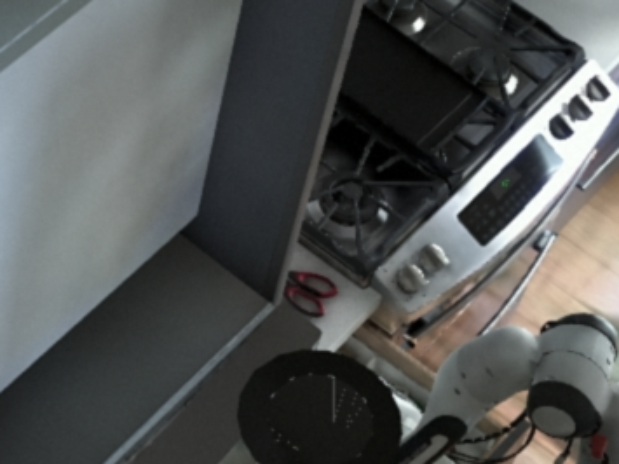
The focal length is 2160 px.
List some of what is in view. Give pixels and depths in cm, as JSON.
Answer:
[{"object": "black griddle", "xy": [389, 95], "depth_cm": 425.1}, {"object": "red handled scissors", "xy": [295, 286], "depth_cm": 400.6}]

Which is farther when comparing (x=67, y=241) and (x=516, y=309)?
(x=516, y=309)

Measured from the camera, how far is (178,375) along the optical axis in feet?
9.396

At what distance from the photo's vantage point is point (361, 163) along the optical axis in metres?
4.166

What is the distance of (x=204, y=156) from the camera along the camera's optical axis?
2829mm

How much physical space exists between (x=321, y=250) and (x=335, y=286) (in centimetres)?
8.7

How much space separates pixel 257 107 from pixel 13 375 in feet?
1.505

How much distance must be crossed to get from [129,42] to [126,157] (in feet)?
0.776

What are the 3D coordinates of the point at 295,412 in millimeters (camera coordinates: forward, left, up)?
(1928, 12, -161)

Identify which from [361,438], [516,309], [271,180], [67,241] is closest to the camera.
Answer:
[361,438]

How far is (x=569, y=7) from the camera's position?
4.573 m

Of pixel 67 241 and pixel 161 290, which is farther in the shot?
pixel 161 290

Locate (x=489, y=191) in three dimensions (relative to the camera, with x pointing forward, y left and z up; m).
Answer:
(4.211, -0.350, 0.080)

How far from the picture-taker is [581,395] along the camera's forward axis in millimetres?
3262

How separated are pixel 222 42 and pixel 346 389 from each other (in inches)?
31.08

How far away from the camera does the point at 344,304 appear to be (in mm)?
4017

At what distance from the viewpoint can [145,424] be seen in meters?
2.810

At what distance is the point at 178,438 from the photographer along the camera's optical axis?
2789 mm
